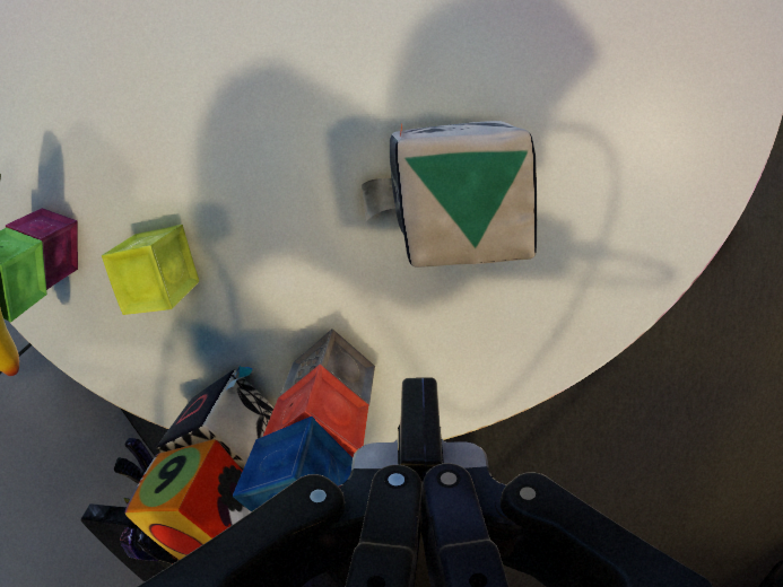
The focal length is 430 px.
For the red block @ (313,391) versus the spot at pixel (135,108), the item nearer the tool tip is the red block @ (313,391).
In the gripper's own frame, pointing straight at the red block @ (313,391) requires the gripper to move down.
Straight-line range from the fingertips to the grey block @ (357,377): 21.9 cm.
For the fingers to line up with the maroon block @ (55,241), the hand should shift 32.3 cm left.
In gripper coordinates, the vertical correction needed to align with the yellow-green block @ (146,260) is 1.6 cm down.
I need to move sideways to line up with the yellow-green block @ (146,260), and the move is 20.3 cm left.
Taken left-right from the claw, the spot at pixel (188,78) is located 17.3 cm left.
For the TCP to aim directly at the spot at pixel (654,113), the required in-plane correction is 19.0 cm right and 9.0 cm up.
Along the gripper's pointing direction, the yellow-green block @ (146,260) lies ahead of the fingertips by 15.7 cm.
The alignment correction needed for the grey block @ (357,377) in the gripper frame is 4.5 cm left and 12.9 cm down.
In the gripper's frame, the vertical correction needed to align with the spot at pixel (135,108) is 9.7 cm up.
